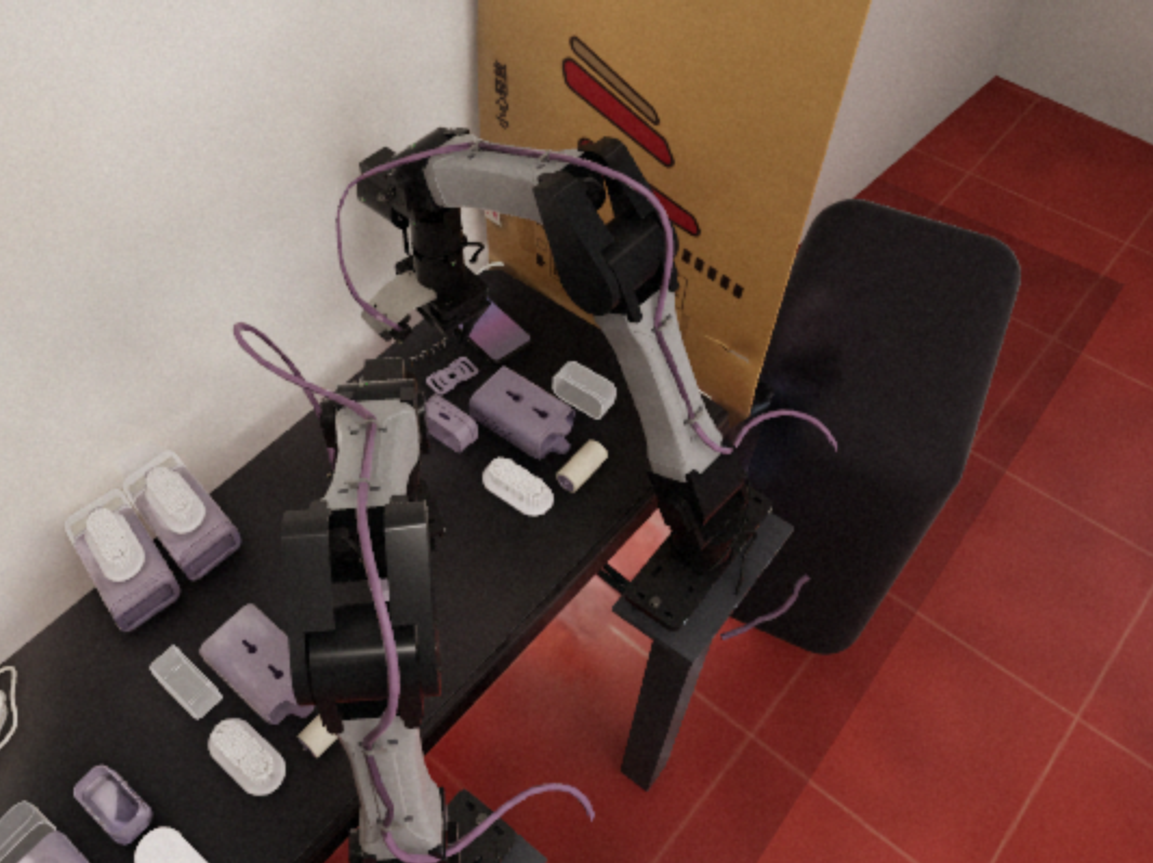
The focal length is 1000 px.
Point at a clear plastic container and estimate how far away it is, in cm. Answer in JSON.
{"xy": [585, 399], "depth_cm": 125.9}
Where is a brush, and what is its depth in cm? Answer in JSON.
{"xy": [254, 760], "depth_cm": 98.2}
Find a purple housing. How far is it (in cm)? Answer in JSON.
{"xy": [258, 678], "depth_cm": 101.5}
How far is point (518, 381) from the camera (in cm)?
122.6
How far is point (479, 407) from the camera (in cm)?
121.2
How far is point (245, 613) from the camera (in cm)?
105.8
